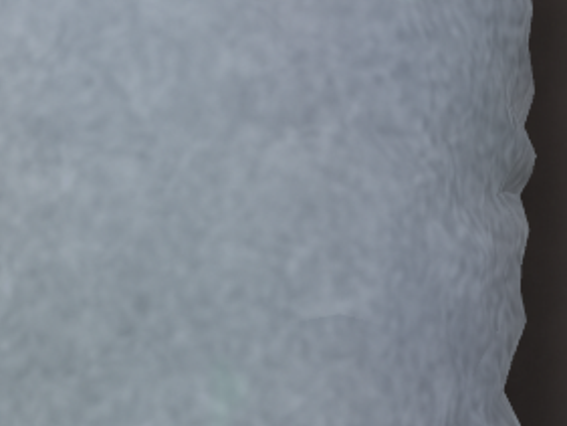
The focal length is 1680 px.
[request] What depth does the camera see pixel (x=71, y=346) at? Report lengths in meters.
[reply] 0.132 meters.
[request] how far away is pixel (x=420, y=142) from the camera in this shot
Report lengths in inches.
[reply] 5.5 inches.
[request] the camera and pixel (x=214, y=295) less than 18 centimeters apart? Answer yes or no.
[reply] Yes.
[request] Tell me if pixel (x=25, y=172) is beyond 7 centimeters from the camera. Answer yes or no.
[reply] Yes.
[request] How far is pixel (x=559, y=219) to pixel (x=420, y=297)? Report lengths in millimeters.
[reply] 69 millimeters.
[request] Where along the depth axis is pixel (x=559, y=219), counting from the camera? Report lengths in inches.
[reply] 8.0 inches.
